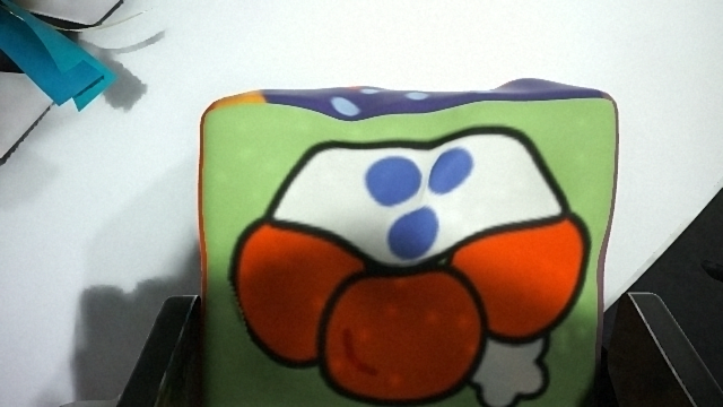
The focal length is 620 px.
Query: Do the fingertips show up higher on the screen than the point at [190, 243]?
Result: No.
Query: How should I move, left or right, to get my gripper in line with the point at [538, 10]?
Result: Right, judging by the image.
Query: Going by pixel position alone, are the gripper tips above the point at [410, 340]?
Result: Yes.
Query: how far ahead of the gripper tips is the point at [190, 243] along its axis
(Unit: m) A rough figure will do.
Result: Approx. 0.05 m.
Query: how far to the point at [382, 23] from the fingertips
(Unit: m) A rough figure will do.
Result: Roughly 0.08 m.
